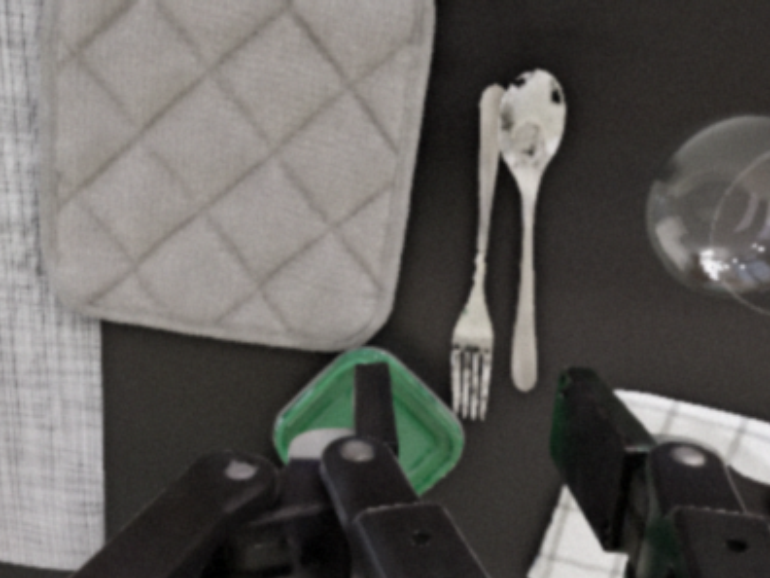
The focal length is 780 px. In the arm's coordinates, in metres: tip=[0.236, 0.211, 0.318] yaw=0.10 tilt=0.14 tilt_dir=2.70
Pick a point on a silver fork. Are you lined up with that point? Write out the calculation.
Silver fork: at (473, 320)
Where the gripper would land: (446, 224)
Offset right in the picture: about 0.018 m
Offset up in the picture: about -0.053 m
Picture right, in the arm's axes = (cos(yaw), sin(yaw)) = (cos(0.10), sin(0.10)) = (0.995, 0.100)
Picture up, in the arm's axes = (-sin(yaw), cos(yaw)) = (-0.100, 0.995)
Move = offset right * picture right + offset up * picture up = 0.018 * (0.995, 0.100) + (-0.053) * (-0.100, 0.995) = (0.023, -0.051) m
Target = tip + move = (0.236, 0.211) + (0.023, -0.051) = (0.259, 0.160) m
Length of the move = sqrt(0.023^2 + (-0.051)^2) = 0.056 m
Lined up (within 0.02 m)? 0.056 >= 0.02, so no
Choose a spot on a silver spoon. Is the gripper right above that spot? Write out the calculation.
Silver spoon: at (520, 121)
Where the gripper would land: (446, 224)
Offset right in the picture: about 0.035 m
Offset up in the picture: about 0.055 m
Picture right, in the arm's axes = (cos(yaw), sin(yaw)) = (cos(0.10), sin(0.10)) = (0.995, 0.100)
Picture up, in the arm's axes = (-sin(yaw), cos(yaw)) = (-0.100, 0.995)
Move = offset right * picture right + offset up * picture up = 0.035 * (0.995, 0.100) + 0.055 * (-0.100, 0.995) = (0.029, 0.058) m
Target = tip + move = (0.236, 0.211) + (0.029, 0.058) = (0.265, 0.269) m
Length of the move = sqrt(0.029^2 + 0.058^2) = 0.065 m
Lined up (within 0.02 m)? 0.065 >= 0.02, so no
